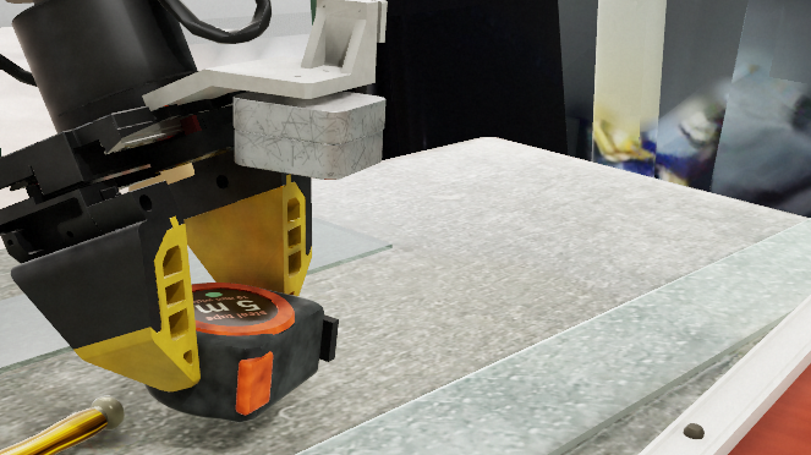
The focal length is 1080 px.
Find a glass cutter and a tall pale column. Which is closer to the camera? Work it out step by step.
Glass cutter: pixel (99, 418), depth ≈ 41.7 cm
Tall pale column: pixel (619, 33), depth ≈ 205.4 cm
Depths: 41.7 < 205.4
Closer to the camera: glass cutter
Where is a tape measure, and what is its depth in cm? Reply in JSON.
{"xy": [239, 329], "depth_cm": 40.3}
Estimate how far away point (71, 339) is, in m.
0.379
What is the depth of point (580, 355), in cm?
52.4
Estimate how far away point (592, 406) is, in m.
0.474
